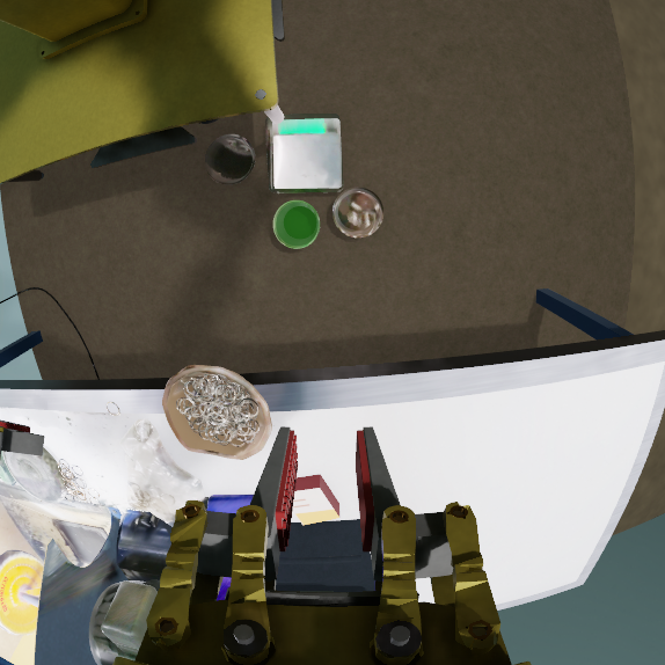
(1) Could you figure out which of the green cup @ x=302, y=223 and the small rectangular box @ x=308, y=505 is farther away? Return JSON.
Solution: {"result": "green cup"}
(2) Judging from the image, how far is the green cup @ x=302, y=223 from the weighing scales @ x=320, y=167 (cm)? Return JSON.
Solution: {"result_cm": 11.8}
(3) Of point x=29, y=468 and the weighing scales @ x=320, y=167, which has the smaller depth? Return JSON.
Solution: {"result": "point x=29, y=468"}
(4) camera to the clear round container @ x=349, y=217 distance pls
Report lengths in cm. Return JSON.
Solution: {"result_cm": 68.8}
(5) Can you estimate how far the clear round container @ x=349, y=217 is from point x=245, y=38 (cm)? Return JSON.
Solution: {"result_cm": 39.1}
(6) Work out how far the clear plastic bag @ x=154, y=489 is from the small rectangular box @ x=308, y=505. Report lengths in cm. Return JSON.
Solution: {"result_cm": 20.1}
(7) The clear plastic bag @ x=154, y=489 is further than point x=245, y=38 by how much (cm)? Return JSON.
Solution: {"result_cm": 8.3}
